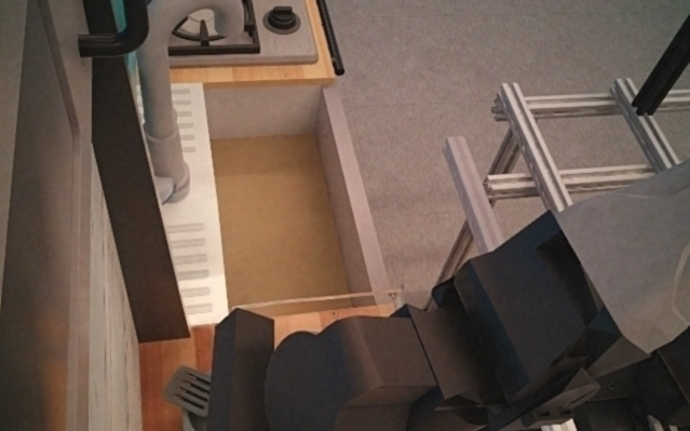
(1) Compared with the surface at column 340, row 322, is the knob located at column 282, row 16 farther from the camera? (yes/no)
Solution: Yes.
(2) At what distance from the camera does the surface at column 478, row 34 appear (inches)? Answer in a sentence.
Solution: By my estimate, the surface at column 478, row 34 is 70.6 inches from the camera.
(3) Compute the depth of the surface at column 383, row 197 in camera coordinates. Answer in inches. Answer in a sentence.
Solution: The surface at column 383, row 197 has a depth from the camera of 56.8 inches.
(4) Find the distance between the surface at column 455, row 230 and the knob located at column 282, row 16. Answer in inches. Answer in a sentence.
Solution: In the real scene, the surface at column 455, row 230 and the knob located at column 282, row 16 are separated by 26.5 inches, point to point.
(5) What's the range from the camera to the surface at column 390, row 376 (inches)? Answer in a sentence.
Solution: Seen from the camera, the surface at column 390, row 376 lies at a depth of 12.0 inches.
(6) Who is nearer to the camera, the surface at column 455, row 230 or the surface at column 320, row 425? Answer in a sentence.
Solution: From the camera's viewpoint, the closer of the surface at column 455, row 230 and the surface at column 320, row 425 is the surface at column 320, row 425.
